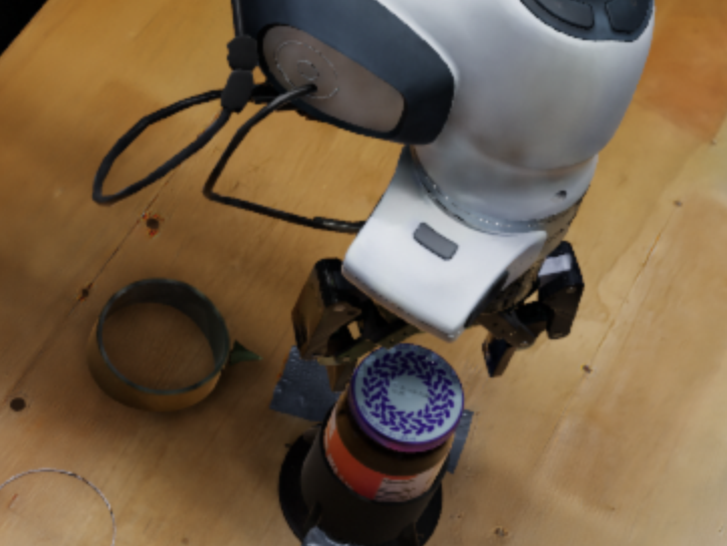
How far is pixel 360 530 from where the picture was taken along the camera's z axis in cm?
121.3

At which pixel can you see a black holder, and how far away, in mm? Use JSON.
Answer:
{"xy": [340, 534], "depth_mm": 1224}

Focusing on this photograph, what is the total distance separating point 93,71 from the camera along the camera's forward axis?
1381 mm

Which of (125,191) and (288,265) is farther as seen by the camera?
(288,265)

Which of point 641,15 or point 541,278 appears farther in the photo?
point 541,278

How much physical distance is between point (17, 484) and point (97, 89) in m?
0.298

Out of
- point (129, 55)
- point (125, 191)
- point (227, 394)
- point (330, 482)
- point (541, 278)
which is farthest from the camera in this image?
point (129, 55)

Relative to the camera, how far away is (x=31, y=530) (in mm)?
1202

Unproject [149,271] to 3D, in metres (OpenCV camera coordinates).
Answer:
(-0.137, -0.001, 1.309)

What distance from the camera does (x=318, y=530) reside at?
1227 millimetres

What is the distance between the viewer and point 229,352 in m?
1.290

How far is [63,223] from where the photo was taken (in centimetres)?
131.5

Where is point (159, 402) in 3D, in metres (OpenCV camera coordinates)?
(-0.125, 0.080, 1.246)

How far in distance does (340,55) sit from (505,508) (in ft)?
1.601

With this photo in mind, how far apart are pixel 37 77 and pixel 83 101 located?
35mm

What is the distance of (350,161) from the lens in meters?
1.385

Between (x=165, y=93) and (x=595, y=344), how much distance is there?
1.106 ft

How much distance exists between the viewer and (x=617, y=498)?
129.0 cm
